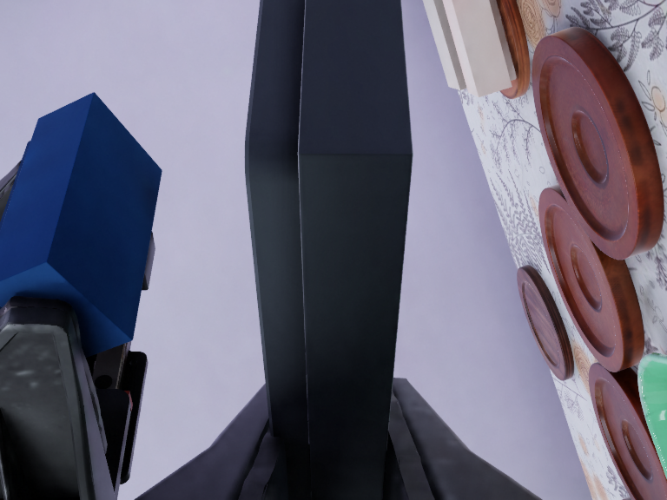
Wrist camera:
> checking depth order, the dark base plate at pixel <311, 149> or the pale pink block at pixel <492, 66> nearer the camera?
The nearer to the camera, of the dark base plate at pixel <311, 149> and the pale pink block at pixel <492, 66>, is the dark base plate.
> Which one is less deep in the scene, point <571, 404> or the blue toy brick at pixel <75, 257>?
Looking at point <571, 404> and the blue toy brick at pixel <75, 257>, the camera sits closer to the blue toy brick at pixel <75, 257>.
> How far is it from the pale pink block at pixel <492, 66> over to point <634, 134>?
Measured in 3D, the distance from the pale pink block at pixel <492, 66> to point <634, 134> is 5.6 inches.
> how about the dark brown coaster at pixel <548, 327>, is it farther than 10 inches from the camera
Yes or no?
Yes.
